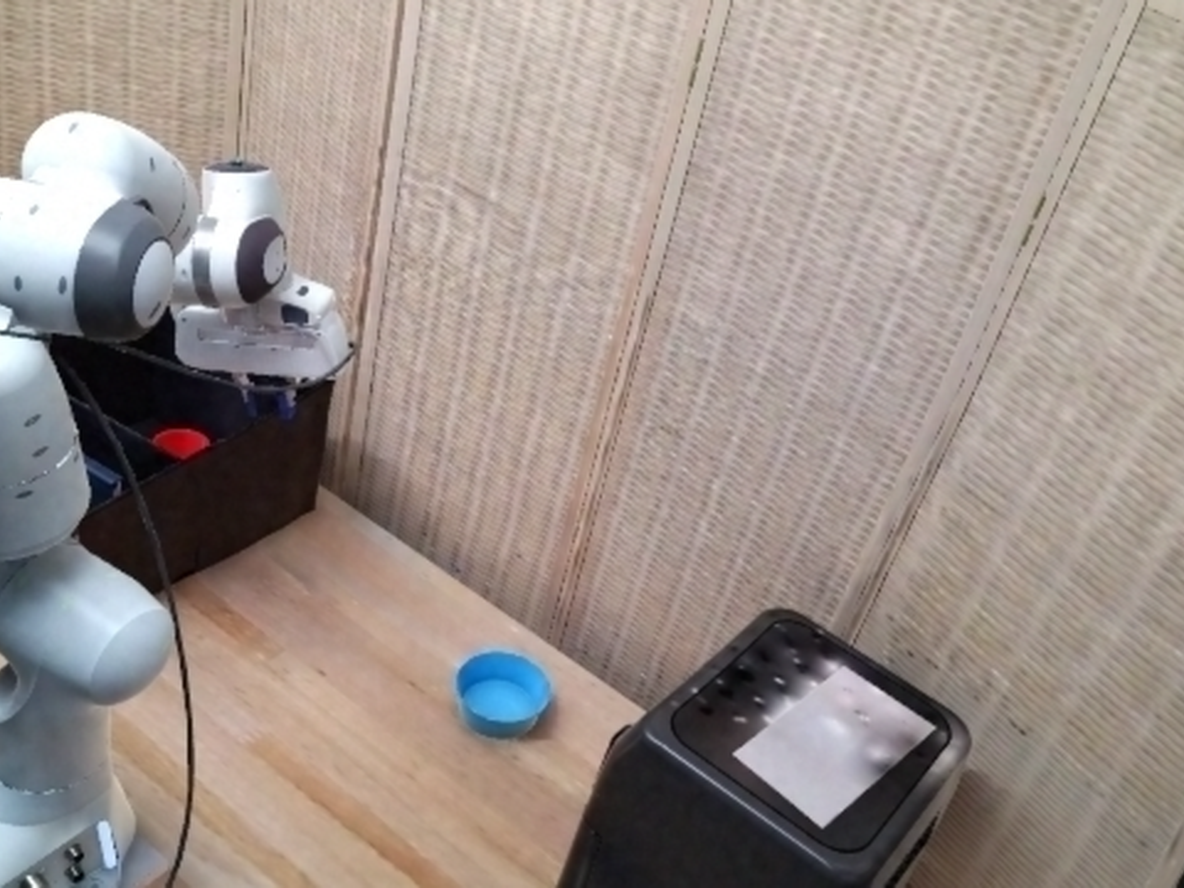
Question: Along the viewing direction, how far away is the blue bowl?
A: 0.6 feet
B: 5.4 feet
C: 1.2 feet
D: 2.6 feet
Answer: B

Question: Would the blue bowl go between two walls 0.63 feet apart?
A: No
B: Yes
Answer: B

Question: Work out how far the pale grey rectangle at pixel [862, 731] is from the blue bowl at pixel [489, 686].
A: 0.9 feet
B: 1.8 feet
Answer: B

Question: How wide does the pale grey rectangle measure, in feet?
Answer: 0.4 feet

